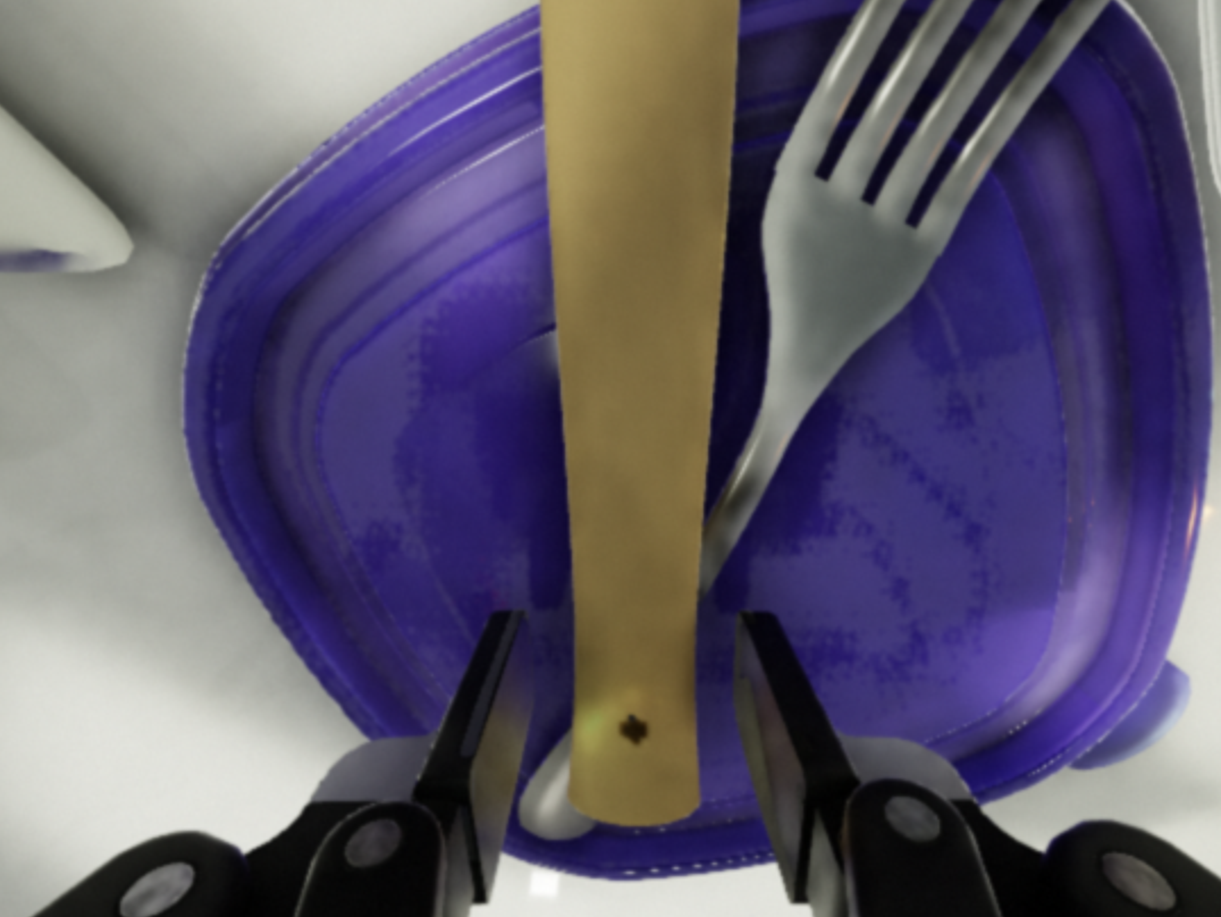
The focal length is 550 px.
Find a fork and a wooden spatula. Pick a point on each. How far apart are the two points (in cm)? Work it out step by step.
Fork: at (831, 268), depth ≈ 7.7 cm
Wooden spatula: at (620, 214), depth ≈ 6.7 cm
Offset in the image plane ≈ 2.9 cm
Depth offset = 7.7 − 6.7 = 1.0 cm
Straight-line distance = √(offset in the image plane² + depth offset²) = √(2.9² + 1.0²) = 3.1 cm
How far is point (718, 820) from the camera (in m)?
0.142
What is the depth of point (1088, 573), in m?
0.108
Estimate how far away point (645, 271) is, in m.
0.069
